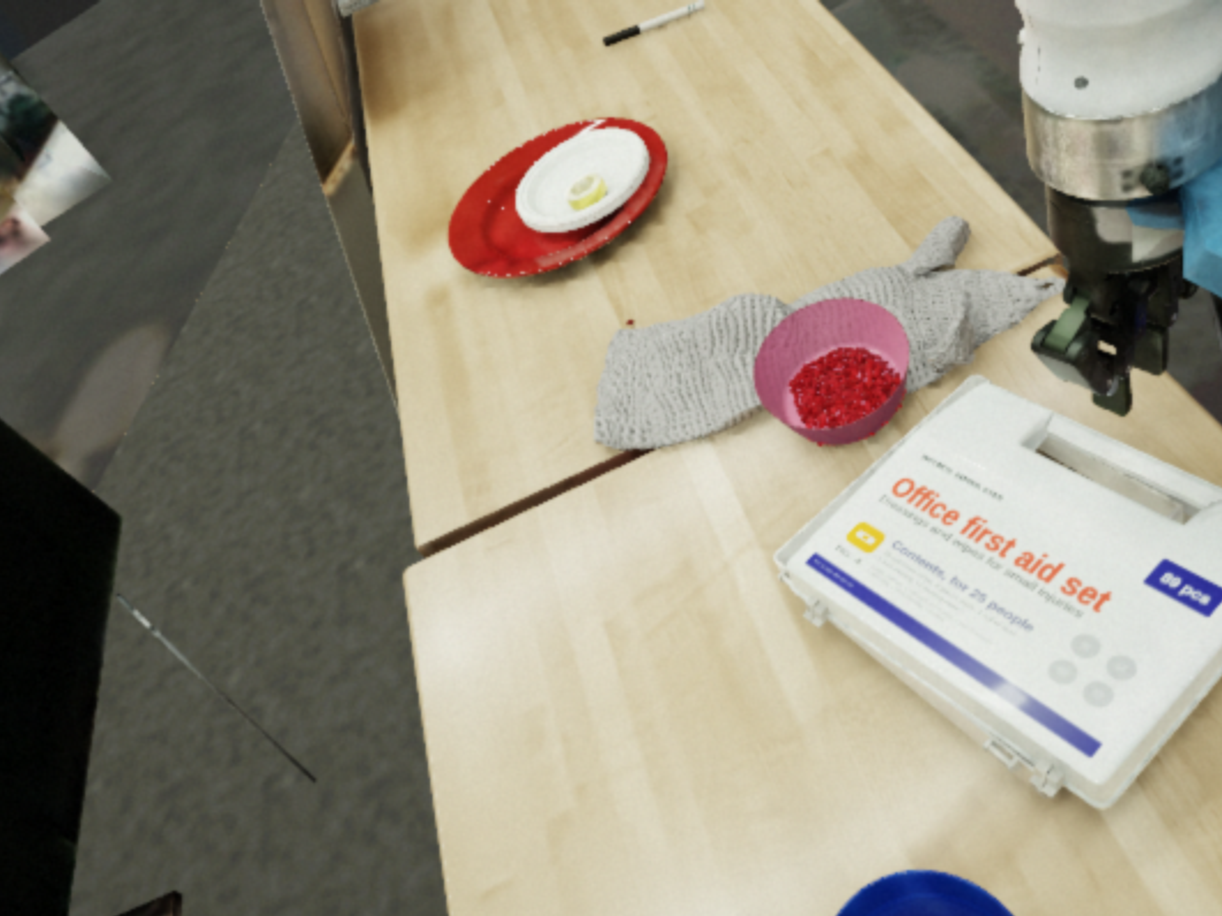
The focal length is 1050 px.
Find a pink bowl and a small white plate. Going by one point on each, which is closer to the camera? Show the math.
Pink bowl: at (868, 325), depth ≈ 82.7 cm
Small white plate: at (546, 182), depth ≈ 117.6 cm
Comparison: 82.7 < 117.6
Closer to the camera: pink bowl
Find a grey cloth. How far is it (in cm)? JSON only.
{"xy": [652, 406], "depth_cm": 88.7}
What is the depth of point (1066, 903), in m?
0.560
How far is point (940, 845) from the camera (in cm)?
60.2
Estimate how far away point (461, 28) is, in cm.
157.6
